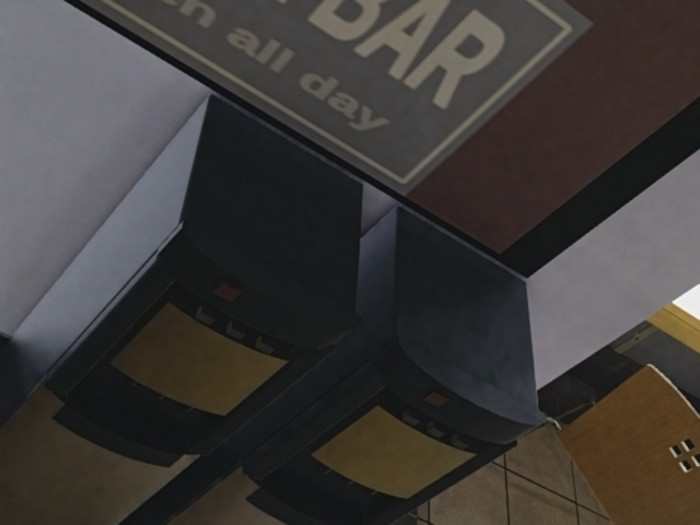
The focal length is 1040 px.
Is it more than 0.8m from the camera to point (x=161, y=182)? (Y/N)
Y

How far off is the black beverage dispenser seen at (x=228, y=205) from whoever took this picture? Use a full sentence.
In this image, the depth of the black beverage dispenser seen at (x=228, y=205) is roughly 1.48m.

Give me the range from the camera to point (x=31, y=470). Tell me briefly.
The distance from the camera to point (x=31, y=470) is 1.77m.

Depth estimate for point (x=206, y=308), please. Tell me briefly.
In camera coordinates, point (x=206, y=308) has a depth of 1.45m.

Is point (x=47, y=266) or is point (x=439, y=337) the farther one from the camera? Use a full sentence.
Out of point (x=47, y=266) and point (x=439, y=337), the one further from the camera is point (x=47, y=266).

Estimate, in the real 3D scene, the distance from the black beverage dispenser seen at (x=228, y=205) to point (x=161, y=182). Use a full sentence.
The actual distance between the black beverage dispenser seen at (x=228, y=205) and point (x=161, y=182) is close to 0.17m.

